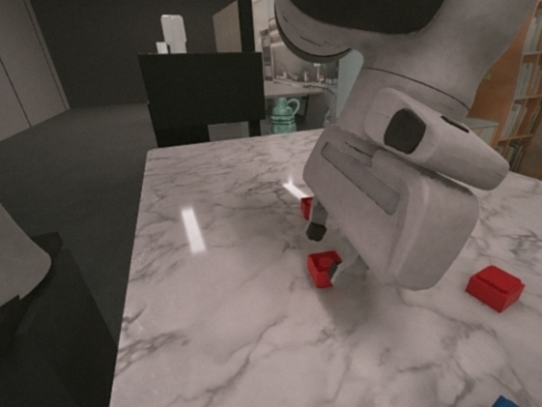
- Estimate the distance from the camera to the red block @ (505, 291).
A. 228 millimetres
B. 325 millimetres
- A. 228 millimetres
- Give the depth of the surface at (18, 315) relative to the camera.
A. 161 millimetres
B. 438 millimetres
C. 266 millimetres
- C. 266 millimetres
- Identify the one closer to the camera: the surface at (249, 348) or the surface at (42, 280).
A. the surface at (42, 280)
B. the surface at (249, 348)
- B. the surface at (249, 348)
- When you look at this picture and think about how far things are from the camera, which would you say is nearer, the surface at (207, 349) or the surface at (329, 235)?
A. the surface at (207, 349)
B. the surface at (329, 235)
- A. the surface at (207, 349)
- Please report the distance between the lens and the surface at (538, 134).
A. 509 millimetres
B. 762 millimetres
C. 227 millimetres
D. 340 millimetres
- B. 762 millimetres
